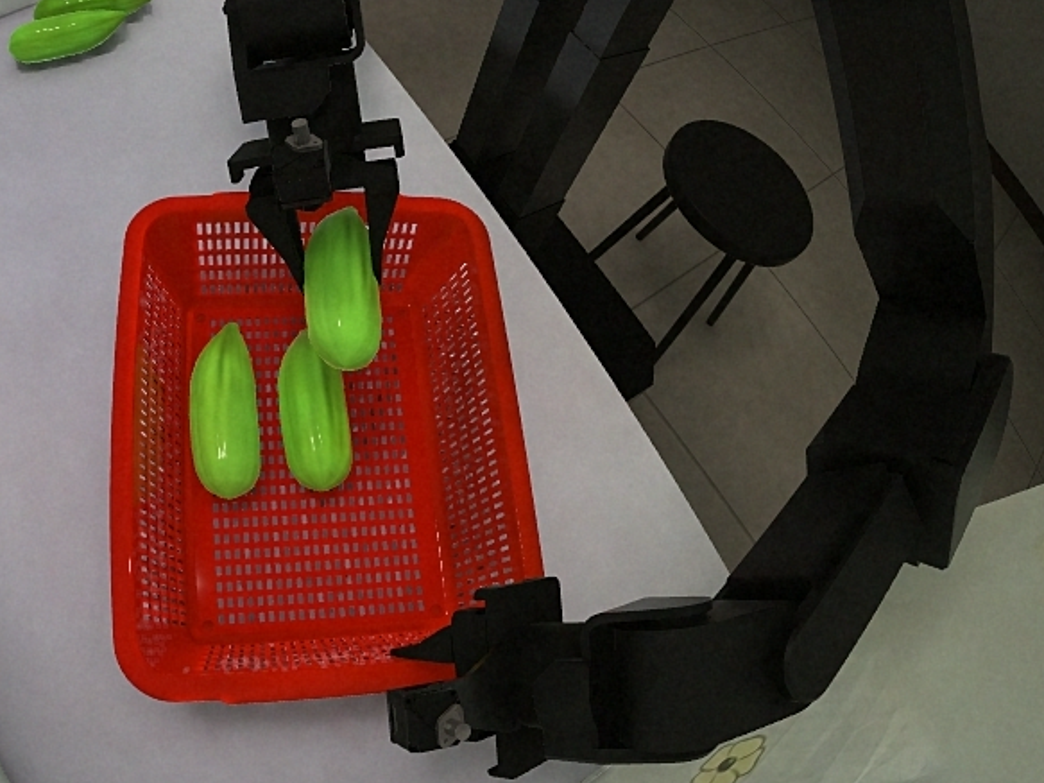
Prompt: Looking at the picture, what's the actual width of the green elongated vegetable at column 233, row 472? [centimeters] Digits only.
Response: 5.0

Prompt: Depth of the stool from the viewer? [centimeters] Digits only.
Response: 112.9

